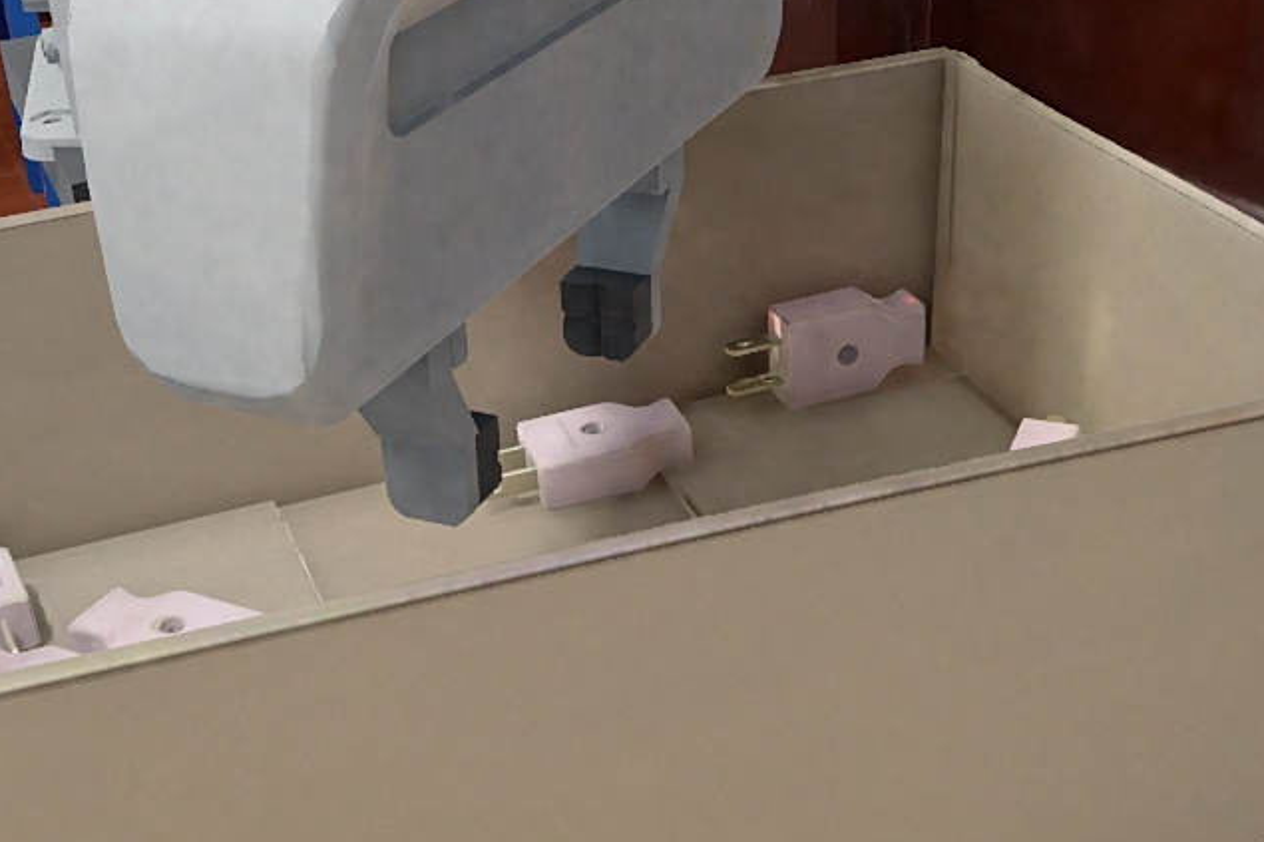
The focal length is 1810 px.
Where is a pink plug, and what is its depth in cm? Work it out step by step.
Pixel: (846, 337)
Endpoints: (813, 296), (836, 397)
Span in the image = sqrt((836 - 813)^2 + (397 - 296)^2) = 104 px
Actual span: about 2.9 cm
Distance from the camera = focal length * actual span / span in the image = 1810 * 2.9 / 104 = 50.5 cm
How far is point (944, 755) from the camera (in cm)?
32.1
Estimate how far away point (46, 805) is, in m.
0.272
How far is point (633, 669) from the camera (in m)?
0.295
